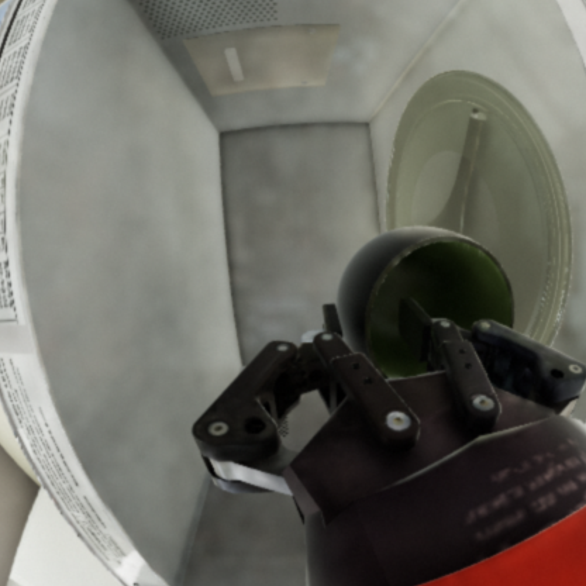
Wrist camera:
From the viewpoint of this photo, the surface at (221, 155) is 38.6cm away.
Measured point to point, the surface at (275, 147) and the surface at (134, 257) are 30.2cm apart.
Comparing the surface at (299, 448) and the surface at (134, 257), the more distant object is the surface at (299, 448).
